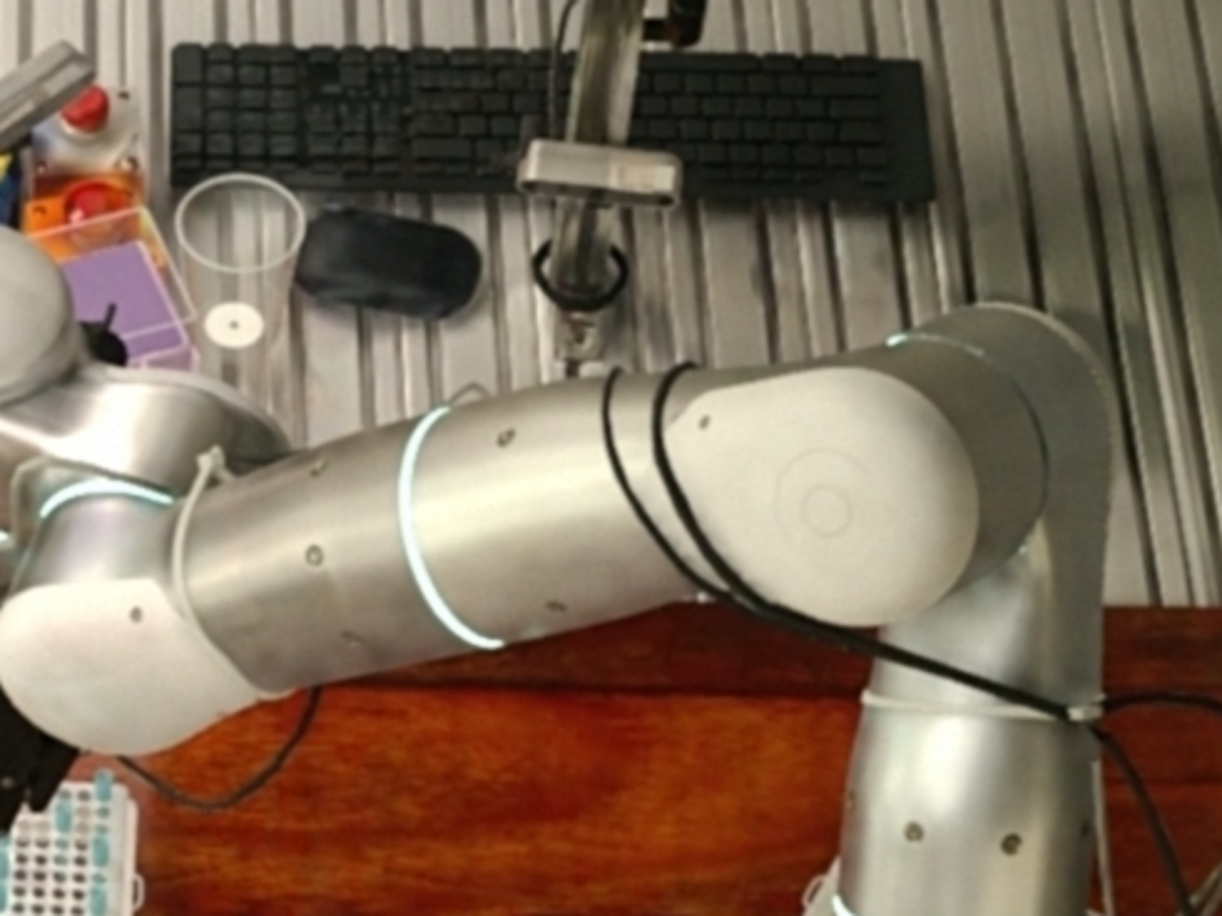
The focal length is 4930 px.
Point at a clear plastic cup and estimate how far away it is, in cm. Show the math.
Position in the image: (222, 270)
Endpoints: (240, 174), (240, 362)
Apparent size = 362 - 174 = 188 px
Actual size ≈ 11.1 cm
Distance = focal length · actual size / apparent size = 4930 · 11.1 / 188 = 291.1 cm
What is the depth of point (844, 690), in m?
2.746
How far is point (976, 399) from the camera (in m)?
1.868
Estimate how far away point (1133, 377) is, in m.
2.876
